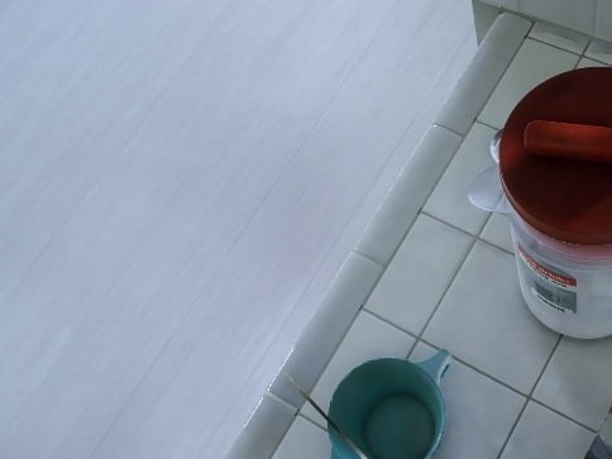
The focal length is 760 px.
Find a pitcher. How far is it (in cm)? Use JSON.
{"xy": [593, 293], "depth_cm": 53.9}
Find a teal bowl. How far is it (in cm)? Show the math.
Location: (378, 406)
Edge pixels: (366, 361), (441, 440)
Apparent size = √((441 - 366)² + (440 - 361)²) = 109 px
Real size ≈ 8.8 cm
Distance = focal length × real size / apparent size = 760 × 8.8 / 109 = 61.4 cm
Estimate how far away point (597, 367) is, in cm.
64.6
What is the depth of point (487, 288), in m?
0.692
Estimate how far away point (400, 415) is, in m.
0.655
